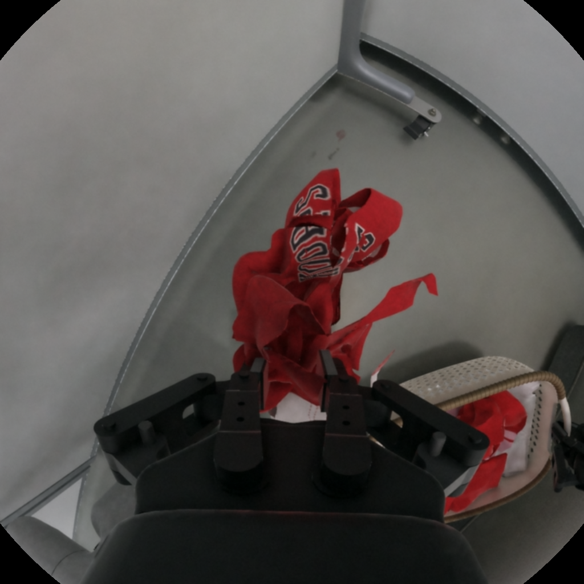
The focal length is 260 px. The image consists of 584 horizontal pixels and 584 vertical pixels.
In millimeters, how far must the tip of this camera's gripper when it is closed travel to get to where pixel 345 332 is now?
58

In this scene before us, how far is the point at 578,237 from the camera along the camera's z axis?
0.360m

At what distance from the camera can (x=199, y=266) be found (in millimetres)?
407

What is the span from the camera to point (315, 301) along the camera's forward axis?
168mm

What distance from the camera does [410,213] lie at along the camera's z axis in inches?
15.31

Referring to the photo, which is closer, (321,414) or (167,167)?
(321,414)

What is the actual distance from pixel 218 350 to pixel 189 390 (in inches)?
12.95

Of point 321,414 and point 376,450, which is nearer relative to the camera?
point 376,450

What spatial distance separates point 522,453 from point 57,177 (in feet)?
2.016

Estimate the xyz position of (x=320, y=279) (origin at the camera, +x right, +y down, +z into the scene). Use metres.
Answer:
(0.020, -0.008, 0.173)

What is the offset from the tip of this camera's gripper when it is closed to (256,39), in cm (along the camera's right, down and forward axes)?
(-3.5, -28.6, 1.0)

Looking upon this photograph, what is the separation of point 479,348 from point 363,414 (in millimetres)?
454

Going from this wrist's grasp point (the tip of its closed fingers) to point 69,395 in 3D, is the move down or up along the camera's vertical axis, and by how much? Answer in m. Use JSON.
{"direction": "down", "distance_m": 0.089}

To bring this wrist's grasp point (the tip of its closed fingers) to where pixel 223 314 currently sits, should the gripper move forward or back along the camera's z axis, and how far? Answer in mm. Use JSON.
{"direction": "forward", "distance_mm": 257}

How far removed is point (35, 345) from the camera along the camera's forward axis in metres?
0.147

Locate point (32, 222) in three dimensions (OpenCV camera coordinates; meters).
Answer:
(-0.173, -0.046, 0.103)

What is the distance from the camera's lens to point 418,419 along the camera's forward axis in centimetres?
7.7

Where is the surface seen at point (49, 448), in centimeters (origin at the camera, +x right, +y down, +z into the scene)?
(-35.6, 22.9, 20.3)

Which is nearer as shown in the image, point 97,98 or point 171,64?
point 97,98

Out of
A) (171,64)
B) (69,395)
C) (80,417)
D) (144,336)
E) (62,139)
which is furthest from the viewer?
(144,336)

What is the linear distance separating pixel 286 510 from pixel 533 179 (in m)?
0.726

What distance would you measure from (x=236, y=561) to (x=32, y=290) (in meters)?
0.227

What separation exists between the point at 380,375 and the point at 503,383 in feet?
0.701

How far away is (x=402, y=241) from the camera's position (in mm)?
390

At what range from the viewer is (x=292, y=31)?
7.08 inches

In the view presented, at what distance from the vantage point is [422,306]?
38.9cm

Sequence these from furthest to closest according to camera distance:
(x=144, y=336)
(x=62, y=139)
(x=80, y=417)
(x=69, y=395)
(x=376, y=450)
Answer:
(x=144, y=336) → (x=80, y=417) → (x=69, y=395) → (x=62, y=139) → (x=376, y=450)
